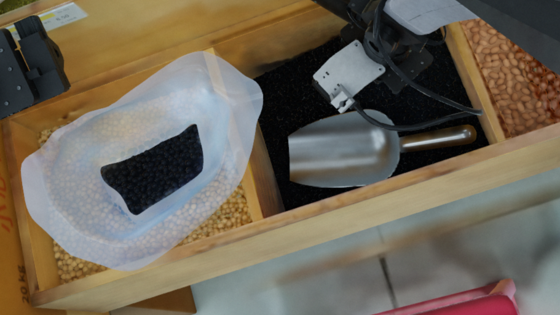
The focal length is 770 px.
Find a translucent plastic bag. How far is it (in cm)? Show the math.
Position in the image: (190, 125)
Opposite edges: (45, 230), (263, 102)
Span in pixels = sqrt((263 - 45)**2 + (230 - 102)**2) = 253 px
True span ~ 30.5 cm
Depth = focal length * true span / span in pixels = 770 * 30.5 / 253 = 92.8 cm
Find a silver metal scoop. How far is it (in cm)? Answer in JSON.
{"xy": [349, 146], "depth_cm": 106.4}
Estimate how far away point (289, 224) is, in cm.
90.8
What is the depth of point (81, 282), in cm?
94.0
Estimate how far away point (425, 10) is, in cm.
68.7
